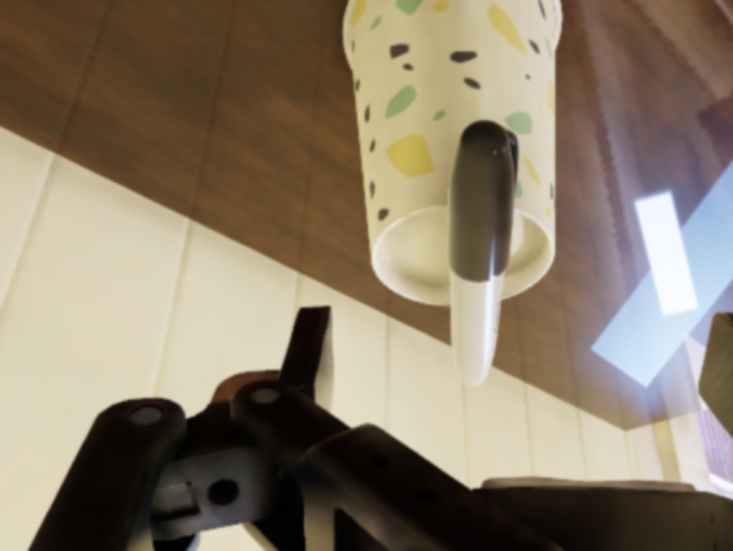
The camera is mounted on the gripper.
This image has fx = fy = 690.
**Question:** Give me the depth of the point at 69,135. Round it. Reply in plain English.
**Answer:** The depth is 34cm.

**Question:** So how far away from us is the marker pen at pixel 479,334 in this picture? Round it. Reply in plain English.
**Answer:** Somewhere near 23cm.

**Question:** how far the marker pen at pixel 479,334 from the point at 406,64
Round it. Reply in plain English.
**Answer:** About 9cm apart.

